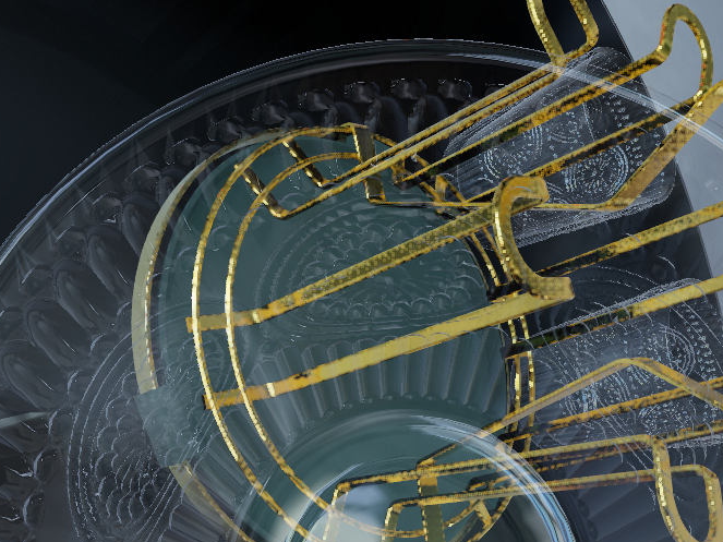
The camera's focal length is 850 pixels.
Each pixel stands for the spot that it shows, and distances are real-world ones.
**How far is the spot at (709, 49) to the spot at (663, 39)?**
0.031 meters

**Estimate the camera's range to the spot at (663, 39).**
0.284 meters

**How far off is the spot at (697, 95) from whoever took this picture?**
0.296 meters

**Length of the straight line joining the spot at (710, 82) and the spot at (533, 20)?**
0.106 meters

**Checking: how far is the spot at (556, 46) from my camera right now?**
0.231 meters

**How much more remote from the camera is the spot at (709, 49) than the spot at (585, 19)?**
0.057 meters

